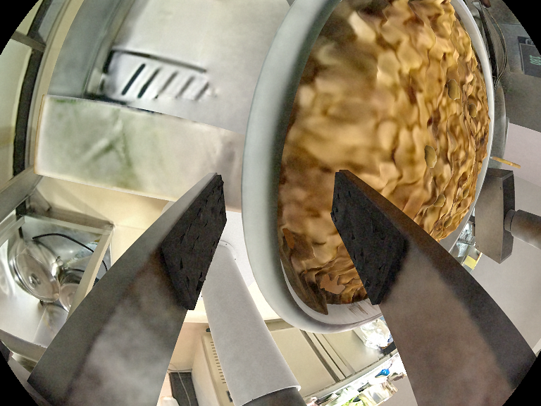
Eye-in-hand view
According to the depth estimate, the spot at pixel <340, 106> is 102 mm from the camera.
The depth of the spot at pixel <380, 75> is 89 mm.
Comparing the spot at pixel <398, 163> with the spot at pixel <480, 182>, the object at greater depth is the spot at pixel <480, 182>.
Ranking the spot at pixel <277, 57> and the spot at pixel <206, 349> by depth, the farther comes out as the spot at pixel <206, 349>.
